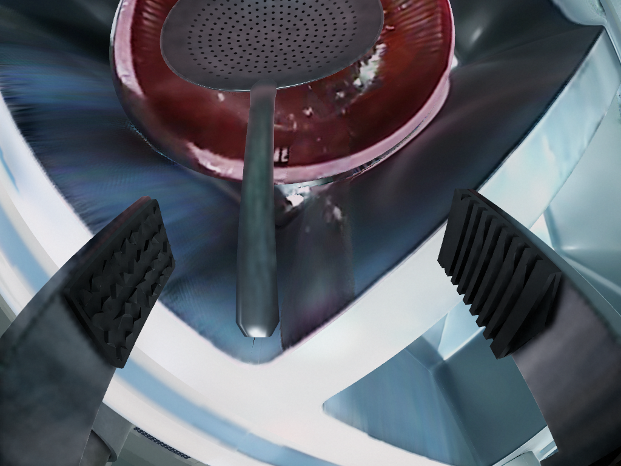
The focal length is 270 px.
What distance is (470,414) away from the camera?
0.403 meters

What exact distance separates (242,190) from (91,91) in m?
0.249

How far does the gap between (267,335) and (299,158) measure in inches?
7.99

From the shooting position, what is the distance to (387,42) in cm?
32.4

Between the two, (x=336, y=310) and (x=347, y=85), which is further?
(x=347, y=85)

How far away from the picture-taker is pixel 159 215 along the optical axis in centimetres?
6.4

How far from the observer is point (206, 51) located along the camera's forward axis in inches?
11.28

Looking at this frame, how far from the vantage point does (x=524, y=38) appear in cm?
20.3

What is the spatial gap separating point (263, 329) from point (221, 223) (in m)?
0.151

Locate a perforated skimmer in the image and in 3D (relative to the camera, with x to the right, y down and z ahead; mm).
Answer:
(275, 54), at (-47, -239, 305)

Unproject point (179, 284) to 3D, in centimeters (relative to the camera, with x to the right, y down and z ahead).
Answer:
(-8.8, 3.5, 16.5)

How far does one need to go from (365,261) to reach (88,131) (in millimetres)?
262

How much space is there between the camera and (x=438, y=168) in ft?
0.579

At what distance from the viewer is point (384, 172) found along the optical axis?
26.4 centimetres

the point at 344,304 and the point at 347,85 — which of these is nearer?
the point at 344,304

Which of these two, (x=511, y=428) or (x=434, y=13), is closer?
(x=434, y=13)

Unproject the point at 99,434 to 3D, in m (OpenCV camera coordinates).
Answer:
(-0.219, 0.209, 0.162)

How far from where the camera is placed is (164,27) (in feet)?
0.820
